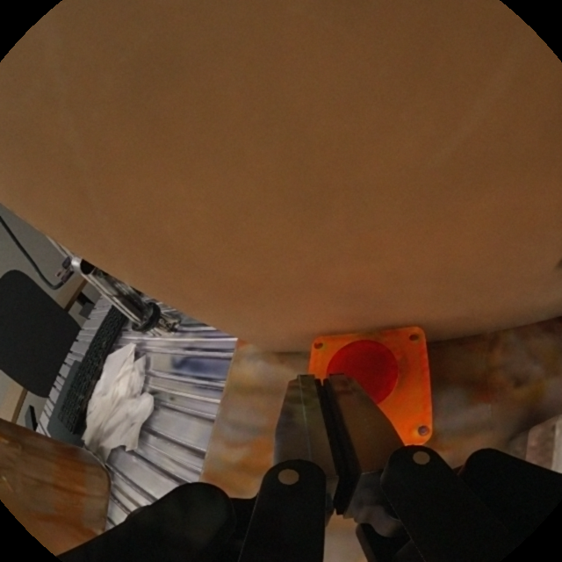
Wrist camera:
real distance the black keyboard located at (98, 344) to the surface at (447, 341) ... 58.5 cm
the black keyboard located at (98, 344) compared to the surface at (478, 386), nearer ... The surface at (478, 386)
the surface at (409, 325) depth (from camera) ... 14.3 cm
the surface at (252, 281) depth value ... 10.2 cm
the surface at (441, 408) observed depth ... 14.3 cm
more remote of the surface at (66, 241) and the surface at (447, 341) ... The surface at (447, 341)
